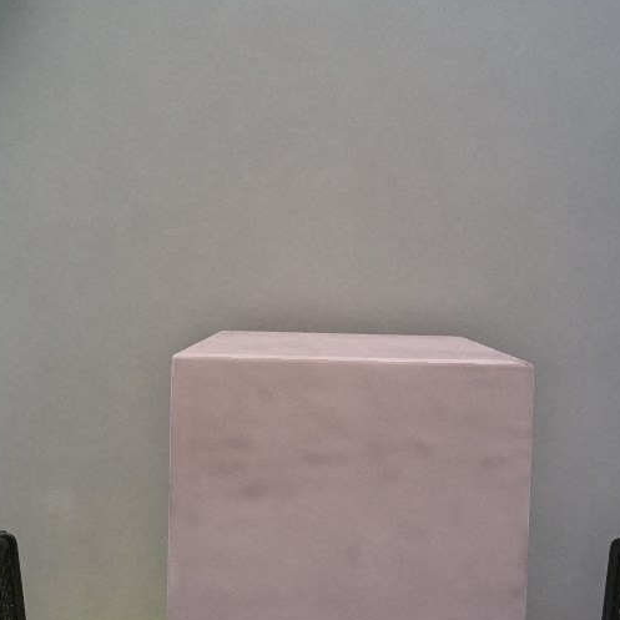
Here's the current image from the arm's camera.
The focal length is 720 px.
| pixel (288, 29) depth | 176 millimetres. |
| pixel (399, 362) observed depth | 118 millimetres. |
| camera range to pixel (265, 406) | 119 millimetres. |
| sensor-to-pixel (616, 440) distance | 179 millimetres. |
| pixel (34, 591) depth from viewpoint | 182 millimetres. |
